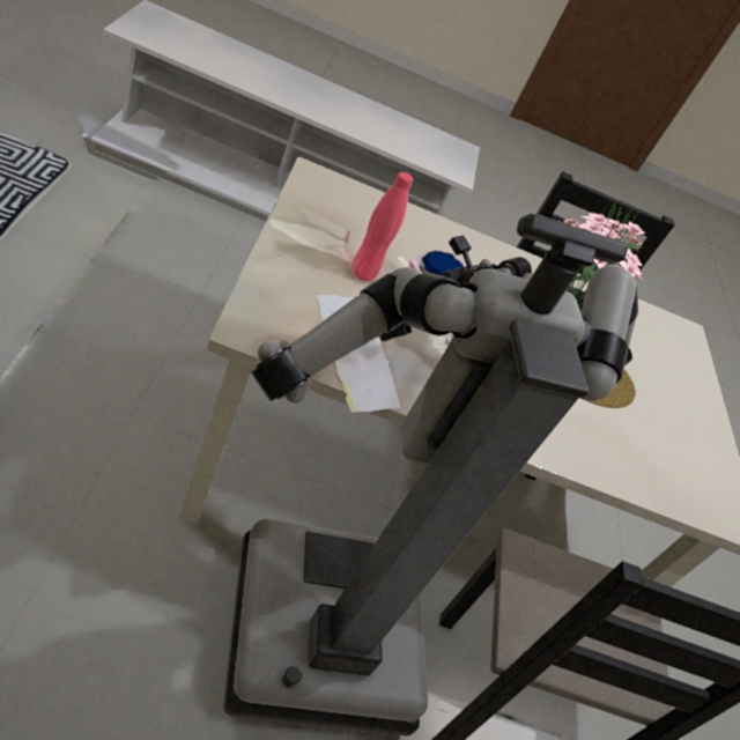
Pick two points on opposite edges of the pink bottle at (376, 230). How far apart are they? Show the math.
Actual size: about 7.0 cm
Edge pixels: (367, 226), (393, 239)
Size in the image = sqrt((393 - 367)^2 + (239 - 226)^2) = 29 px
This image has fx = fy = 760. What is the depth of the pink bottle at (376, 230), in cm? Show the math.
Depth = focal length * actual size / size in the image = 760 * 7.0 / 29 = 183.4 cm
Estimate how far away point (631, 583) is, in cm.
131.5
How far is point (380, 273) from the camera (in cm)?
198.8
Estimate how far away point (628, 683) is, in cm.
154.1
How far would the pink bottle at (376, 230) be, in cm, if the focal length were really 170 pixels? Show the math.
Depth = focal length * actual size / size in the image = 170 * 7.0 / 29 = 41.0 cm
